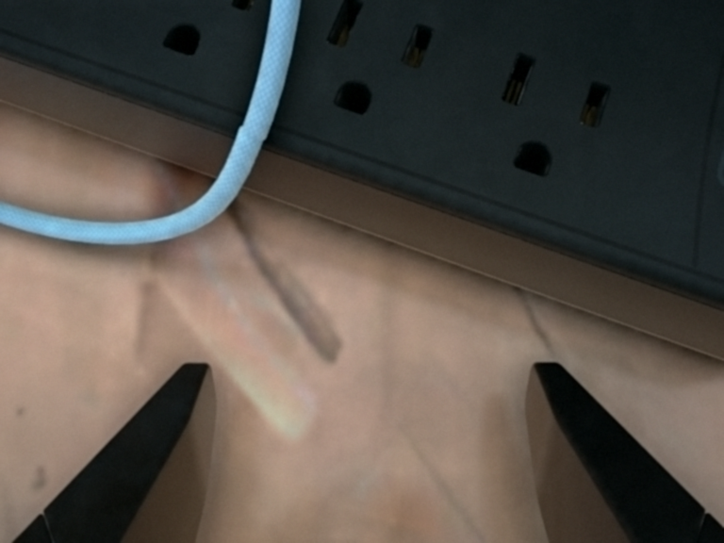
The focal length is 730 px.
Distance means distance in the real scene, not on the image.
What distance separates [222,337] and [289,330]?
0.042 feet

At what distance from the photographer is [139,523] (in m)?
0.085

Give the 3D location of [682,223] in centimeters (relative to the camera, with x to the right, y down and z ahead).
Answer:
(4.9, -0.7, 11.0)

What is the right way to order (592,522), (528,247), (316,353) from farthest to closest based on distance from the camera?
(316,353) > (528,247) > (592,522)

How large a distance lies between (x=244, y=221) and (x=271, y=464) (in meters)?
0.047

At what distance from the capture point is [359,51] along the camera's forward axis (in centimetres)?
11.8

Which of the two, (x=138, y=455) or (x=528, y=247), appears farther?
(x=528, y=247)

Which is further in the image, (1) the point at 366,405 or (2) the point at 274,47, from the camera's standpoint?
(1) the point at 366,405

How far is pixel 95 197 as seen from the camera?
14.5 cm

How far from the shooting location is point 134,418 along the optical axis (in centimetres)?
9.9

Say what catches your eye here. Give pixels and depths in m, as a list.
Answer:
- light blue cable (236, 160): 0.112 m

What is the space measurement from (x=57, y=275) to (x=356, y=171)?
6.6 cm

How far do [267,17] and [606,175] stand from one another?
6.0cm

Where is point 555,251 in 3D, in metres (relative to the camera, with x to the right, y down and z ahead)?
(0.030, -0.003, 0.113)

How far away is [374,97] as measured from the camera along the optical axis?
4.57 inches

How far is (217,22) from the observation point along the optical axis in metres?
0.120

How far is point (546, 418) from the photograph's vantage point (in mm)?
104

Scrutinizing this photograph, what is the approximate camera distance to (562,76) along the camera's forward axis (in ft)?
0.384
